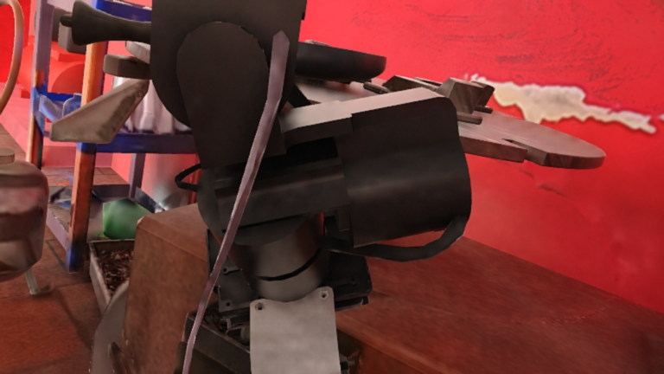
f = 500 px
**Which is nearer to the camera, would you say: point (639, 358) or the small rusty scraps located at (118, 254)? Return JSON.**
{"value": "point (639, 358)"}

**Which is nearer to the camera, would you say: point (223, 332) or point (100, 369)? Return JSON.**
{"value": "point (223, 332)"}

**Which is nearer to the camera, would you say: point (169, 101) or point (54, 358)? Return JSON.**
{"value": "point (169, 101)"}

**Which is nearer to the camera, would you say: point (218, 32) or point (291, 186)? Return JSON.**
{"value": "point (218, 32)"}

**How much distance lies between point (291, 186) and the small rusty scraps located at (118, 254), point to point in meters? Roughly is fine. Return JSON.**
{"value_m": 1.33}

